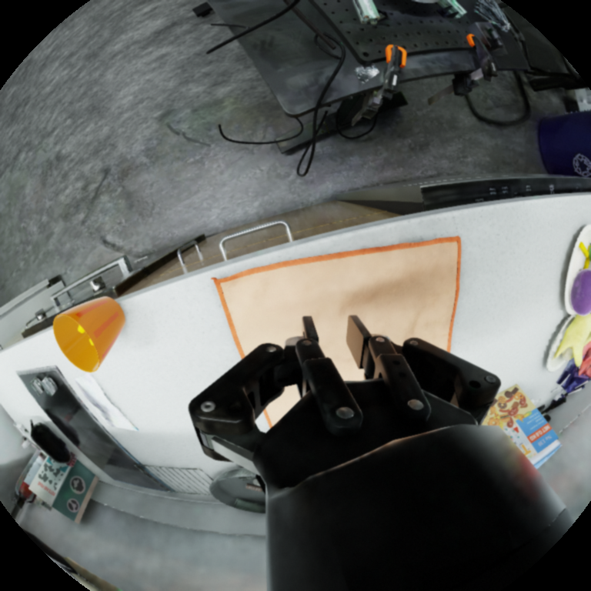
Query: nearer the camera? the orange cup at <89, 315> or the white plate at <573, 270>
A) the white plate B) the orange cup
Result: B) the orange cup
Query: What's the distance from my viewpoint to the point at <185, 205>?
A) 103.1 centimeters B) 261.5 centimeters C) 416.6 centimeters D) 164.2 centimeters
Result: A) 103.1 centimeters
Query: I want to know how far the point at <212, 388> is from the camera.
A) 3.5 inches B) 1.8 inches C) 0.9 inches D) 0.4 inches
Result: A) 3.5 inches
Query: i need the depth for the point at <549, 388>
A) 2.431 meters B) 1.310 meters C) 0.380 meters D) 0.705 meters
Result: C) 0.380 meters
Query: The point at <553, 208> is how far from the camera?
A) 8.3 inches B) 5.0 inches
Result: A) 8.3 inches
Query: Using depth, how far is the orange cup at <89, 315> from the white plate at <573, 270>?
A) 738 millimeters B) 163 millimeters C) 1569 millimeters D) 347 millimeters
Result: A) 738 millimeters
